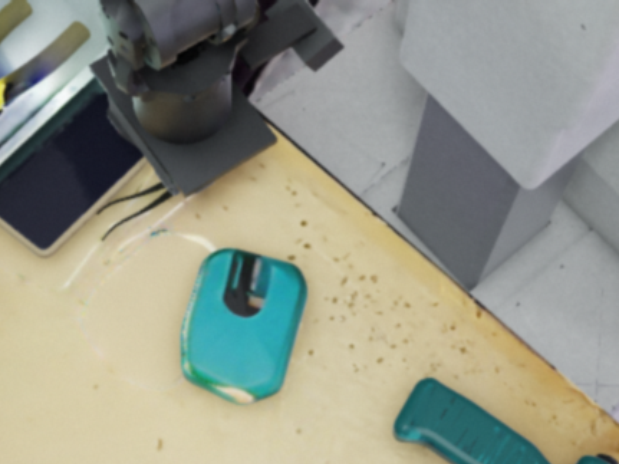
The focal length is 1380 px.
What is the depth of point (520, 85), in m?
1.031
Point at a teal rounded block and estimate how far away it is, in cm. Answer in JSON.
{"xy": [247, 354], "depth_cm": 85.6}
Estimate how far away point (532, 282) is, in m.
1.448
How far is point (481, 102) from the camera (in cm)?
109.9
